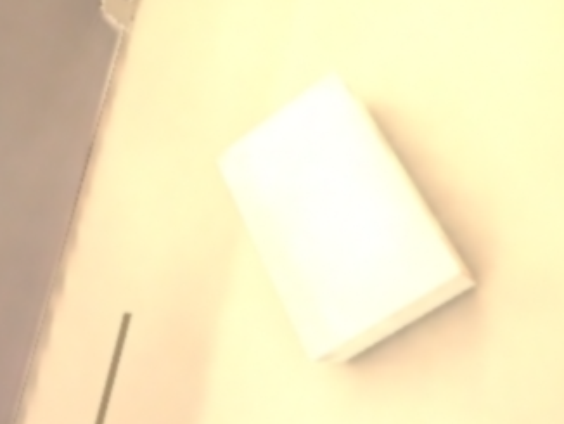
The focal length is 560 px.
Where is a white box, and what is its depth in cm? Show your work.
Pixel: (343, 218)
Endpoints: (266, 120), (397, 328)
Span in the image = sqrt((397 - 266)^2 + (328 - 120)^2) = 246 px
Actual span ≈ 25.3 cm
Depth = focal length * actual span / span in the image = 560 * 25.3 / 246 = 57.6 cm
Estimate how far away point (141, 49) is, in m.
0.814
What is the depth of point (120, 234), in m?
0.755
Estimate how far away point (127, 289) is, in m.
0.730
